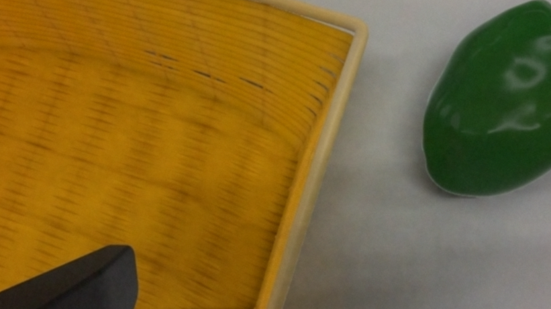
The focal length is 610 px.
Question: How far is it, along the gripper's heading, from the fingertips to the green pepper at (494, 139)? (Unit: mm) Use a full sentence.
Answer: The gripper's remaining advance to be level with the green pepper at (494, 139) is 162 millimetres.

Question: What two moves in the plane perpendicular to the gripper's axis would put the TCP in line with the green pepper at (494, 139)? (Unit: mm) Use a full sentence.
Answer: The sideways and vertical offset from the gripper's axis to the green pepper at (494, 139) is 63 millimetres right and 23 millimetres down.

